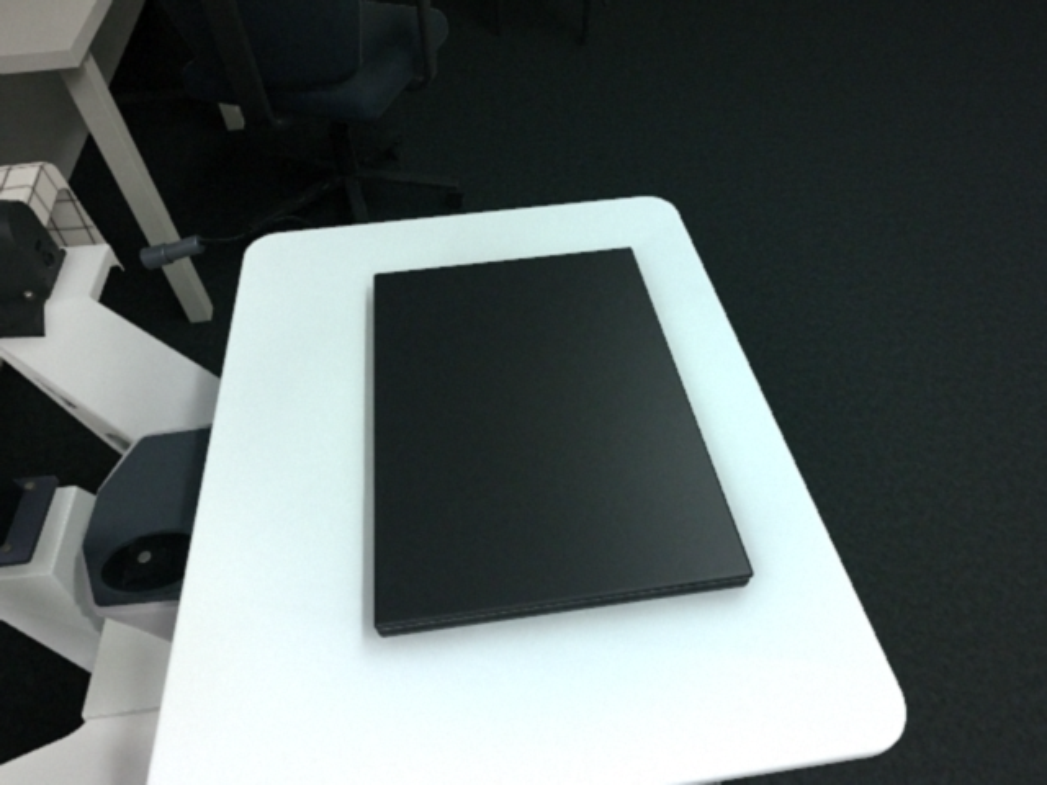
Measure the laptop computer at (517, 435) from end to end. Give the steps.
Physical size: about 22.9 cm
Opposite edges: (373, 456), (693, 411)
Apparent size = sqrt((693 - 373)^2 + (456 - 411)^2) = 323 px
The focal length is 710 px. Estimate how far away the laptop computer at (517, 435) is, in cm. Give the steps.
Distance from the camera = focal length * physical size / apparent size = 710 * 22.9 / 323 = 50.3 cm
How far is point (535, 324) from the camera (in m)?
0.572
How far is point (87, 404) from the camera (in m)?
0.691
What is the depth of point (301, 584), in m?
0.451
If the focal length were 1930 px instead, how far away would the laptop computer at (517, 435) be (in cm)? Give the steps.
Distance from the camera = focal length * physical size / apparent size = 1930 * 22.9 / 323 = 136.8 cm
